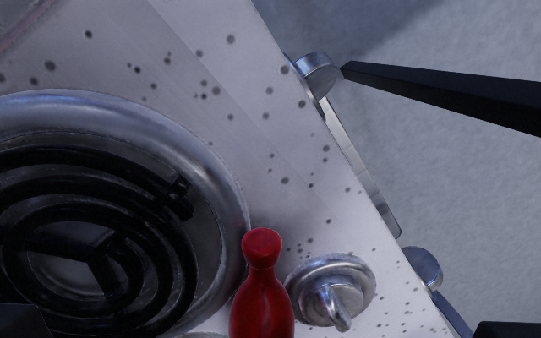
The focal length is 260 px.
Q: Is the dial at (316,297) less than 30 centimeters out from the lens?
A: Yes.
Q: Is pixel (285,8) less than 30 centimeters out from the lens?
A: No.
Q: Is pixel (325,226) less than 7 centimeters out from the lens?
A: No.
Q: Is the red sauce bottle at (275,315) less than 5 centimeters out from the lens?
A: No.
Q: Is pixel (333,178) less than 6 centimeters out from the lens?
A: No.
